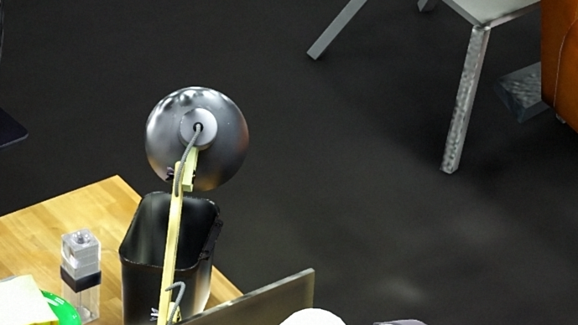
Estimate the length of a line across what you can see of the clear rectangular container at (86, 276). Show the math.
True size ≈ 6.4 cm
Edges: (60, 276), (101, 276)
Apparent size = 101 - 60 = 41 px
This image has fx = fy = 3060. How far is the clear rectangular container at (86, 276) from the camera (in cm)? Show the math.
Depth = focal length × true size / apparent size = 3060 × 6.4 / 41 = 477.7 cm
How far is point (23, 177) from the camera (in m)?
6.278
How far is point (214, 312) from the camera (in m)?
4.333
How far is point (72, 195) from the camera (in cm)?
502.6
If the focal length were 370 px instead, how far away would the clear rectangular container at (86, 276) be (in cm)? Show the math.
Depth = focal length × true size / apparent size = 370 × 6.4 / 41 = 57.8 cm
